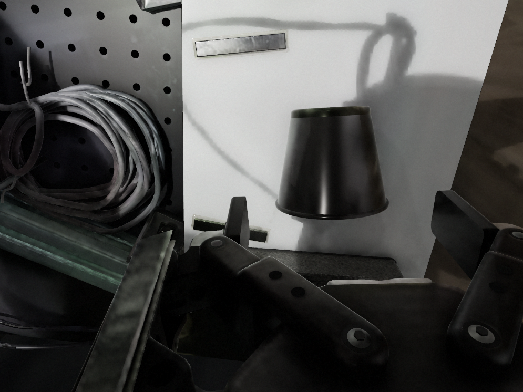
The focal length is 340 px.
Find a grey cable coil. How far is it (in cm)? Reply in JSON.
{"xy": [22, 116], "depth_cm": 26.8}
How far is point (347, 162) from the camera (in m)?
0.186
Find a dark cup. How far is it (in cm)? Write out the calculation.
Pixel: (321, 155)
Edge pixels: (326, 107), (332, 219)
Size in pixels = √((332 - 326)² + (219 - 107)²) = 112 px
True size ≈ 6.2 cm
Distance = focal length × true size / size in pixels = 340 × 6.2 / 112 = 18.8 cm
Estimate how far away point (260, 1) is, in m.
0.209
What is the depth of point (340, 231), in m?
0.268
